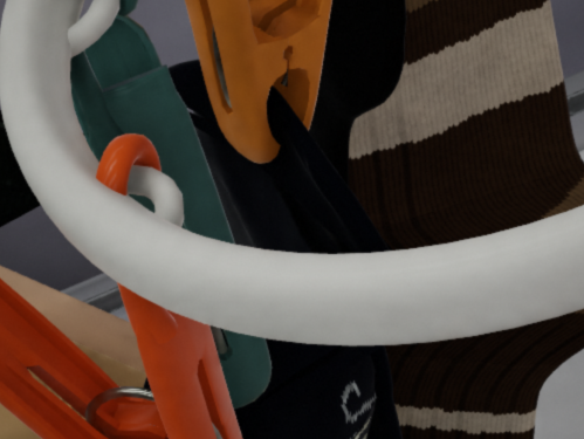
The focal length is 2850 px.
**What is the distance between the camera and the white clip hanger at (157, 249)? (in inches) Roughly is fine. Digits only.**
13

**Where along the depth axis is pixel (455, 420), counting from the camera? (in inches) Roughly is fine. Digits only.**
26

**Give the depth of pixel (200, 194) relative to the camera. (in inches) Roughly is fine. Digits only.**
16

**What distance is there between the white clip hanger at (157, 249) and pixel (572, 399)? (in inches) Roughly is fine. Digits only.**
23

**Which sits in front relative to the camera, pixel (390, 194) or pixel (572, 399)?**
pixel (390, 194)

**Kindly provide the distance between pixel (338, 404) and pixel (455, 420). (in inches) Roughly is fine. Digits only.**
9

